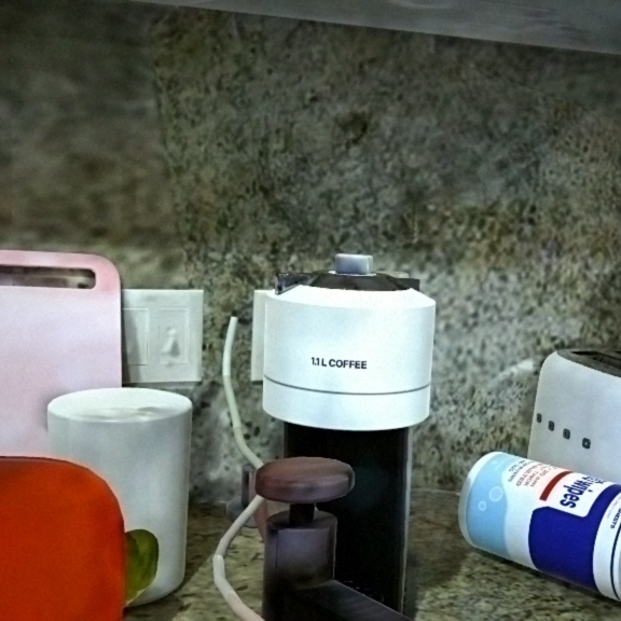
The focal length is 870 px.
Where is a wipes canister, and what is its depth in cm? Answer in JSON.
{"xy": [567, 539], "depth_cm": 84.0}
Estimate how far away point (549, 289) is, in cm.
119.8
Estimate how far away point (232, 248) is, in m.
1.053
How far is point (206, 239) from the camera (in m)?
1.042
